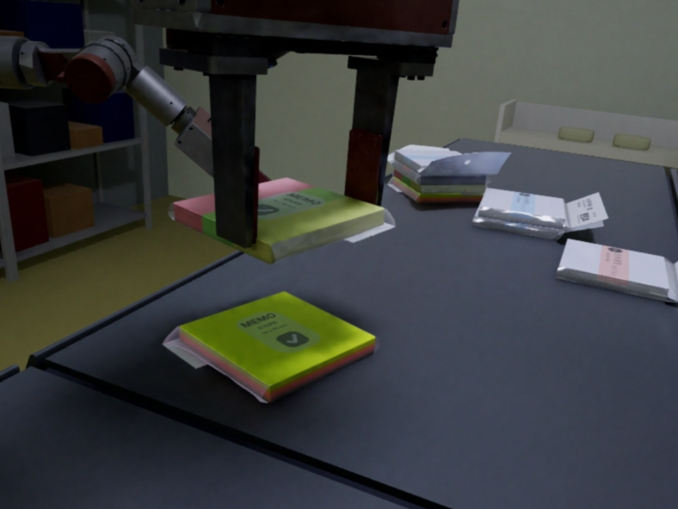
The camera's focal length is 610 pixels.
Q1. From the camera's point of view, is the white note packet near [549, 214] or the pink green yellow note packet near [291, 234] farther away? Reply in plain English.
A1. Looks like the white note packet.

Q2. Farther one, the spot at pixel [270, 204] or the spot at pixel [618, 332]? Reply in plain English.
A2. I'd go with the spot at pixel [618, 332].

Q3. Which one is closer up, the spot at pixel [620, 425] or the spot at pixel [517, 340]? Reply in plain English.
A3. It looks like the spot at pixel [620, 425] is nearer.

Q4. What is the depth value of the spot at pixel [586, 323], in centimetres? Reply in plain English.
A4. 40.1 centimeters or so.

Q5. Find the depth of the spot at pixel [143, 363]. Answer in centimetres. Reply in plain English.
A5. Roughly 31.6 centimeters.

Q6. Any idea how far the pink green yellow note packet near [291, 234] is from the white note packet near [549, 214], in centimetres? Reply in plain English.
A6. Looks like 35.7 centimeters.

Q7. Range to the spot at pixel [458, 344], in centimetres? Reply in plain English.
A7. Roughly 36.1 centimeters.

